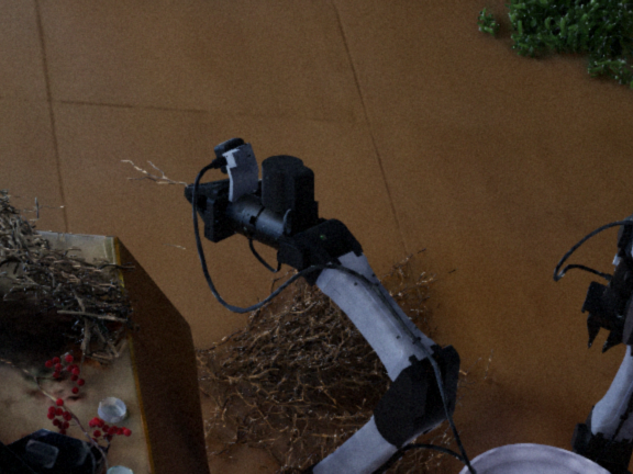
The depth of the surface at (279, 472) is 3.44 m.
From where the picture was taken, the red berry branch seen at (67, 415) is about 2.80 m away.
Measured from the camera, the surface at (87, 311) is 2.91 m away.
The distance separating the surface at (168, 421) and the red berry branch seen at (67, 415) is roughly 0.25 m.
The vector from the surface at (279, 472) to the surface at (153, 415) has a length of 0.54 m.
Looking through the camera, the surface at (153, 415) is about 2.94 m away.
